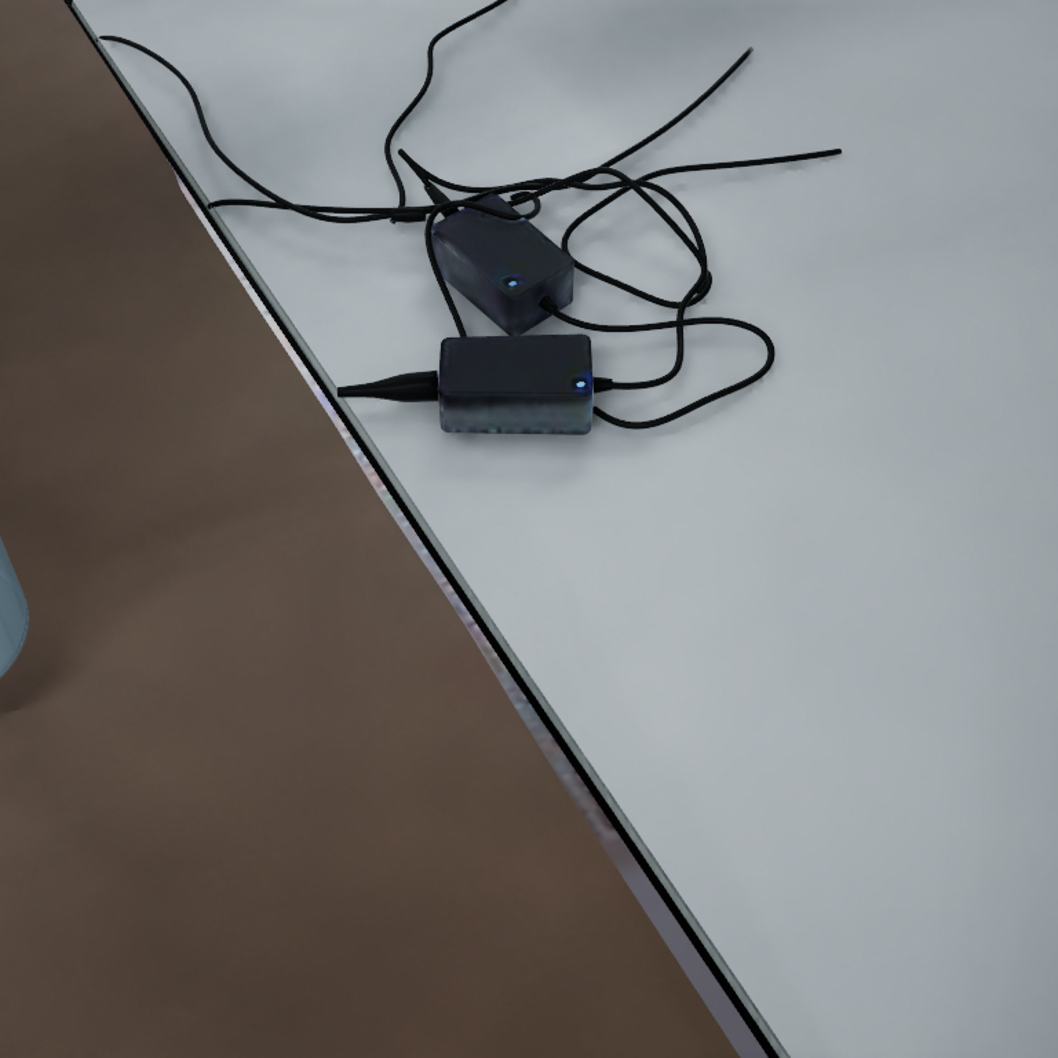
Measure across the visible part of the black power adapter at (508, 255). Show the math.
Actual size ≈ 5.6 cm
Edge pixels: (469, 301), (534, 226)
Apparent size = √((534 - 469)² + (301 - 226)²) = 99 px
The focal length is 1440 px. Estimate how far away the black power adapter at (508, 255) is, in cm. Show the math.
Depth = focal length × actual size / apparent size = 1440 × 5.6 / 99 = 81.5 cm
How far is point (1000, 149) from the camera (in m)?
0.887
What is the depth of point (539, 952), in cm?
57.3
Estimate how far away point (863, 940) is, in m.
0.567
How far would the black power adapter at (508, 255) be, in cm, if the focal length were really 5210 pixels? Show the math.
Depth = focal length × actual size / apparent size = 5210 × 5.6 / 99 = 294.7 cm
